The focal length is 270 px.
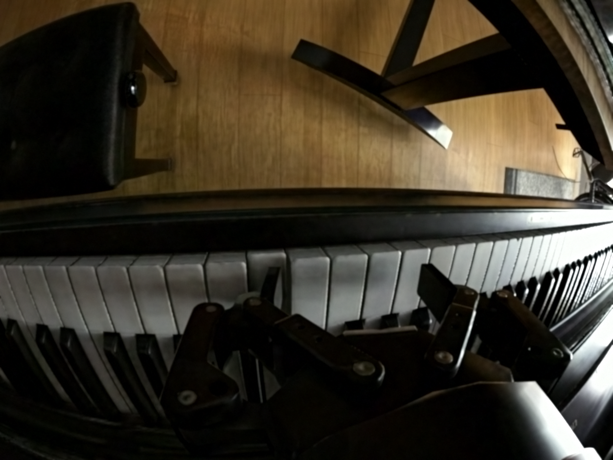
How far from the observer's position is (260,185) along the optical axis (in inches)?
34.17

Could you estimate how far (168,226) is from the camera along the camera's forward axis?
0.468 feet

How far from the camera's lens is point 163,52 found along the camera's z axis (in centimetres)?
67.0

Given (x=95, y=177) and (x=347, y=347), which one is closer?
(x=347, y=347)

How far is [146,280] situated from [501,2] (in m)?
0.467

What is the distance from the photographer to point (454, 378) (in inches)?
2.55

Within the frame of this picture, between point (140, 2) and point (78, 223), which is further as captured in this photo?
point (140, 2)

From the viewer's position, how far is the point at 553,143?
1.171m

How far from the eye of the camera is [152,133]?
0.740 meters

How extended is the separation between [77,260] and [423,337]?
0.658 ft

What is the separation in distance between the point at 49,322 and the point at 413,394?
0.738 ft

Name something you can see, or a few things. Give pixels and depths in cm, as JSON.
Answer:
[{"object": "white key", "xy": [517, 270], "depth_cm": 20.2}, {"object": "piano bench", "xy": [57, 123], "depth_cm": 27.9}]

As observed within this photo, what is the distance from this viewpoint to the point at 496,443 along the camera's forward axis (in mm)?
23

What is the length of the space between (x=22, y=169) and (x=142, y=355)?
0.463 metres

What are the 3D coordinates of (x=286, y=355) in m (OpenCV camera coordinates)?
(-0.007, 0.045, 0.089)

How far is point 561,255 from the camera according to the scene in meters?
0.226

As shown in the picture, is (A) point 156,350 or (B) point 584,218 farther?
(B) point 584,218

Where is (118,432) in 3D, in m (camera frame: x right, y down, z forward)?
(-0.158, 0.170, 0.138)
